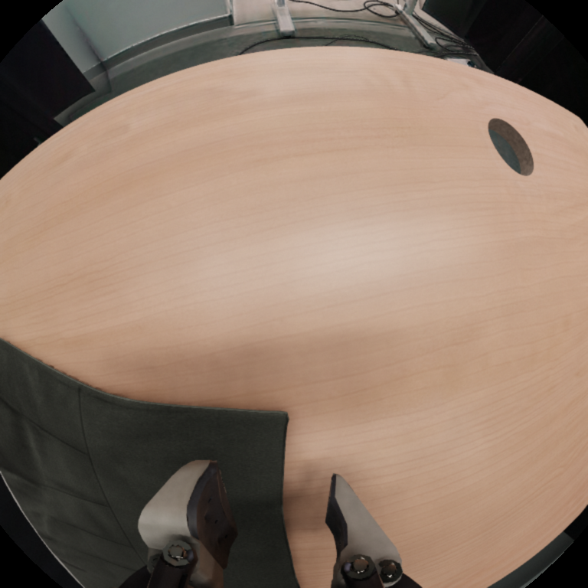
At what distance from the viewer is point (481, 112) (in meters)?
0.116

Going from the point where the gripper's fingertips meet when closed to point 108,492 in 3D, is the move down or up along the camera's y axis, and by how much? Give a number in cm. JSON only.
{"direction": "down", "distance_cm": 5.1}

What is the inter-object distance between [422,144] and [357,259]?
0.265 ft

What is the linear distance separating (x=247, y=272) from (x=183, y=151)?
0.077 metres

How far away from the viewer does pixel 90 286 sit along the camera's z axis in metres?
0.111

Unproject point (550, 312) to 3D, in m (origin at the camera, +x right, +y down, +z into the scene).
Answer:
(0.172, 0.013, 0.112)

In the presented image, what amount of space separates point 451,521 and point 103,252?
28.2cm

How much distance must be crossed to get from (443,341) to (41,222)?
0.851 ft

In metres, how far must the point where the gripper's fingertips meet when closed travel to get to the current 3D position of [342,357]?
0.060

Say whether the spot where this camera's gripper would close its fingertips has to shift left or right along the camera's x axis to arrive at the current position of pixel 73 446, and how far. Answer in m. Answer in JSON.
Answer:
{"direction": "left", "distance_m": 0.137}

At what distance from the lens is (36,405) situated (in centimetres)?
10.3

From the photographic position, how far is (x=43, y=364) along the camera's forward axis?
0.105 meters

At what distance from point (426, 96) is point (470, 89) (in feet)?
0.179

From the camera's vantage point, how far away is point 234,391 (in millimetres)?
110

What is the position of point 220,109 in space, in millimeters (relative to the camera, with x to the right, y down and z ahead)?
(-41, -104, 115)

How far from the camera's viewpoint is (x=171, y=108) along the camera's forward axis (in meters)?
0.115

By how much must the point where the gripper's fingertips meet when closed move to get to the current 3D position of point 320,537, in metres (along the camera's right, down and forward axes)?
(0.022, 0.069, 0.012)

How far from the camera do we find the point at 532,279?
11.2 centimetres

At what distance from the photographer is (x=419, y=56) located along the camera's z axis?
11.7 cm

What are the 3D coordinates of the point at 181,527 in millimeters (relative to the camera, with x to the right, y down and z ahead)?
(-32, 66, 47)

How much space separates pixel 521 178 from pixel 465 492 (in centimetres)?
21.6

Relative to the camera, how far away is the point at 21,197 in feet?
0.371
